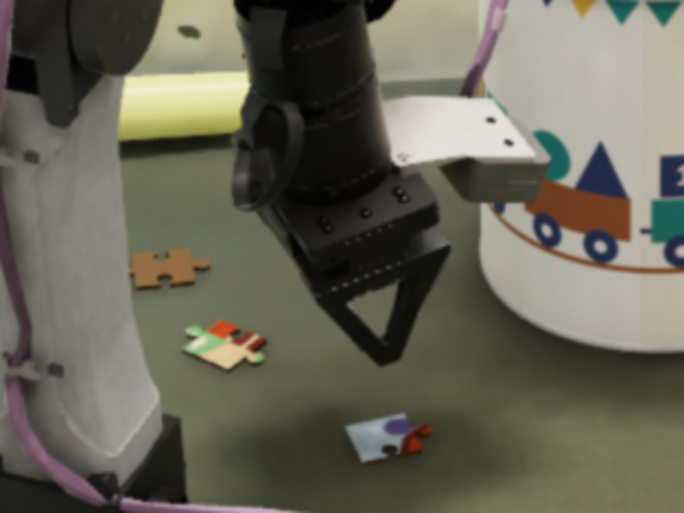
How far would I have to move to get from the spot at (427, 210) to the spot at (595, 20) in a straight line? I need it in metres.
0.14

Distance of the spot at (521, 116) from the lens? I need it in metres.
2.00

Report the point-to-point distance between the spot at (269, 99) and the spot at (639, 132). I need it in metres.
0.21

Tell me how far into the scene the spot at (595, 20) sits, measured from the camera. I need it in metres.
1.95

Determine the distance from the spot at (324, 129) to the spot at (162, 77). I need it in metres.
0.36

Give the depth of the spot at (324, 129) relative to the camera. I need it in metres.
1.85

